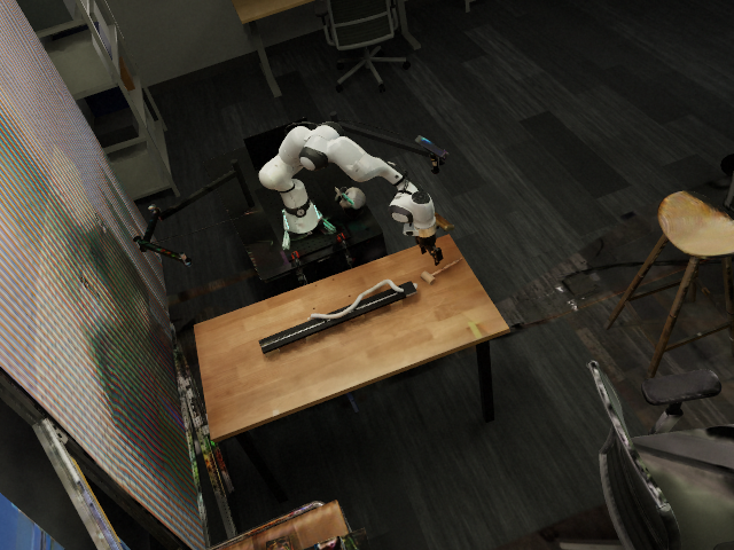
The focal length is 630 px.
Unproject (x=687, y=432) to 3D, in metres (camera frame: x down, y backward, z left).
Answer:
(0.573, -2.292, -1.164)

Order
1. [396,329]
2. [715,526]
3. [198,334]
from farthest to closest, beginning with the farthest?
[198,334], [396,329], [715,526]

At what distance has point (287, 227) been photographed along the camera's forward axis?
9.618 feet

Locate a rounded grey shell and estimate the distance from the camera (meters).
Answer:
(351,207), 2.888 meters

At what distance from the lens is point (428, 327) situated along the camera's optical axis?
2.510 metres

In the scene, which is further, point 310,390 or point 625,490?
point 310,390

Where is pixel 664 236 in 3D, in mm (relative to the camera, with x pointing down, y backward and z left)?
(-163, -2670, -1259)

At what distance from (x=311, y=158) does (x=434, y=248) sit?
1.983ft

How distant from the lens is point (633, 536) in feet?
6.844

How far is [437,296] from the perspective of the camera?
261.1cm

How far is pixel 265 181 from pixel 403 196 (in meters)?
0.600

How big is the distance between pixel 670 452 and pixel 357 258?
59.91 inches

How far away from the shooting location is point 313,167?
2.390 m

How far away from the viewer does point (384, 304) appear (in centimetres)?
256.0

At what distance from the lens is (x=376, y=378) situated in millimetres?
2395

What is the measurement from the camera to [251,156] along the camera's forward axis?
3.303m

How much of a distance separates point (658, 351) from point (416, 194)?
1343mm

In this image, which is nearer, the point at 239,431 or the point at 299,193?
the point at 239,431

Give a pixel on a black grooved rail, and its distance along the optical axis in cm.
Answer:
(302,332), 253.1 cm

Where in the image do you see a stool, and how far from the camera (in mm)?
(702,222), 2572 mm
